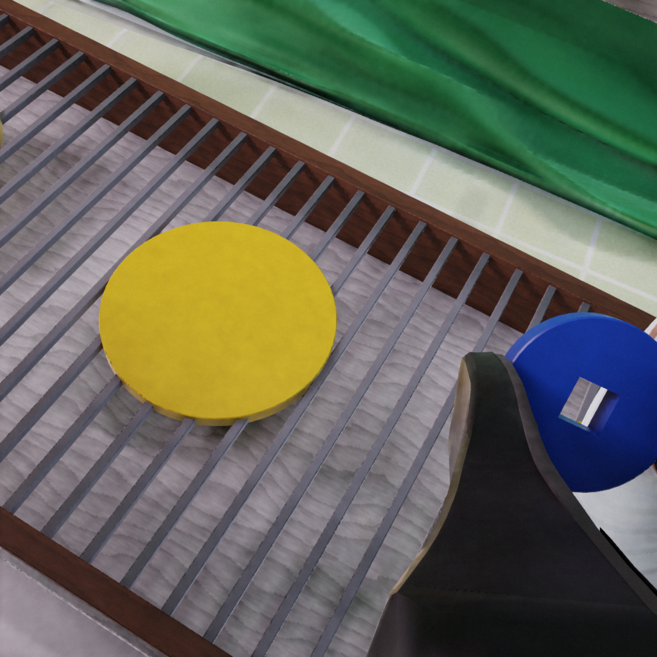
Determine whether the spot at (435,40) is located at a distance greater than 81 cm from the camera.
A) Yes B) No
B

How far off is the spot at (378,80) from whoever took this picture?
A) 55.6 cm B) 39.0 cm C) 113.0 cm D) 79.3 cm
B

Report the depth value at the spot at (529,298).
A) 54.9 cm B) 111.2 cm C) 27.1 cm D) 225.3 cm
C

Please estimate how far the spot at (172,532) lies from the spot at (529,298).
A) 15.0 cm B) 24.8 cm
A

